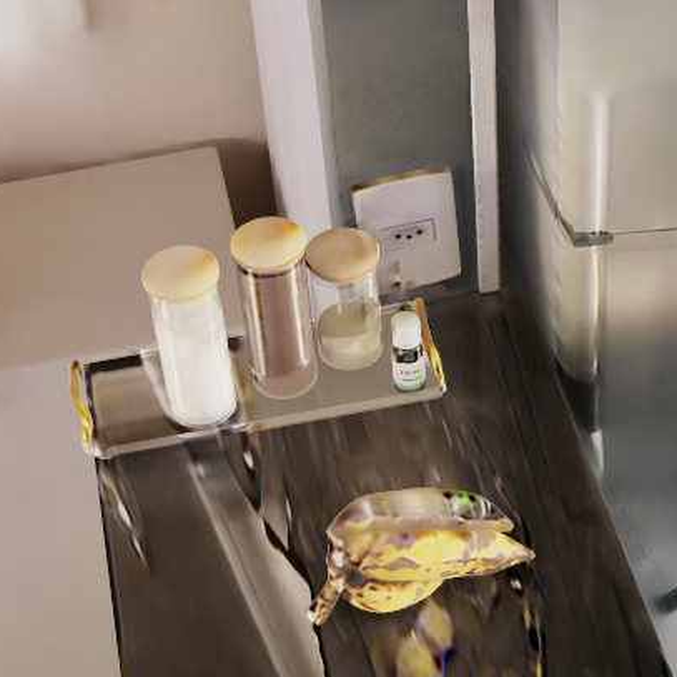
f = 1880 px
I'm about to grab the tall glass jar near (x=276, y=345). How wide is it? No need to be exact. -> 6 cm.
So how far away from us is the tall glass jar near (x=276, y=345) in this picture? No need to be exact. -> 153 cm.
